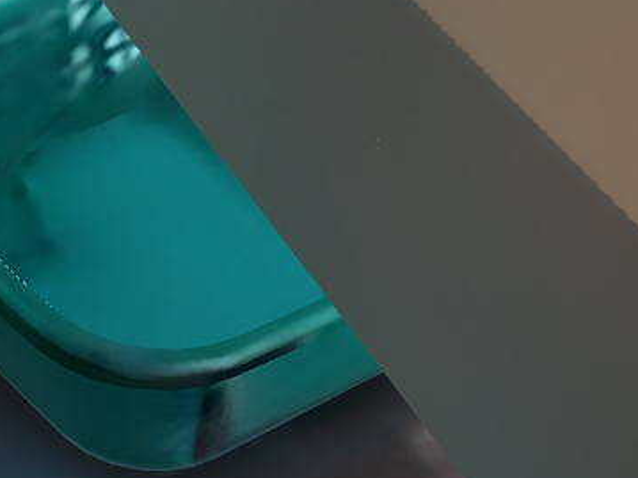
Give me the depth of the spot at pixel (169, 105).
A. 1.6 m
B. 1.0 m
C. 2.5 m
A
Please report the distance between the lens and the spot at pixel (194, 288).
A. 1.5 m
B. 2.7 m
A
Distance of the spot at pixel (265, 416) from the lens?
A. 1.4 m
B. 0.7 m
A
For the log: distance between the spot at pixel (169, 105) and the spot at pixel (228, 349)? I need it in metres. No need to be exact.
0.2 m
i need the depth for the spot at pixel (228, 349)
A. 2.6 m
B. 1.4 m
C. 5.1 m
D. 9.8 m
B
